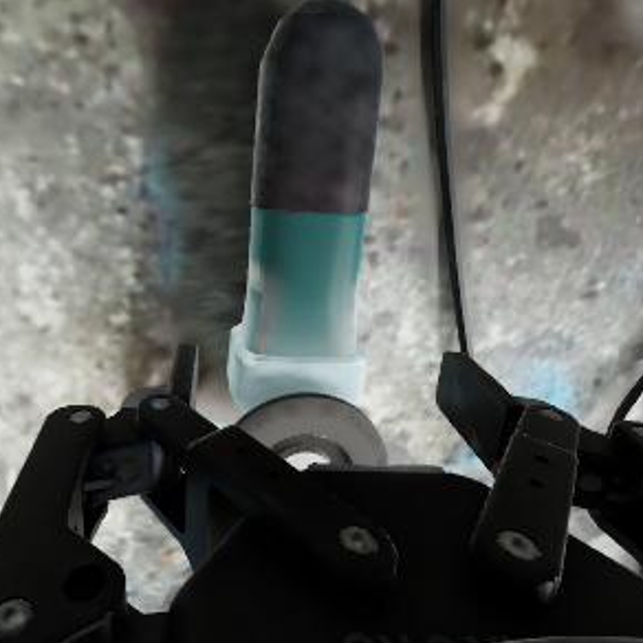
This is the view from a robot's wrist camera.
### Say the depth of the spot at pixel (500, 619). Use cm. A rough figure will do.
8 centimeters

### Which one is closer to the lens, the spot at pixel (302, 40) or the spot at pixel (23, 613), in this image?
the spot at pixel (23, 613)

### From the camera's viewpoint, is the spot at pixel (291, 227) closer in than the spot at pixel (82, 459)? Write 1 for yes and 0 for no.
0

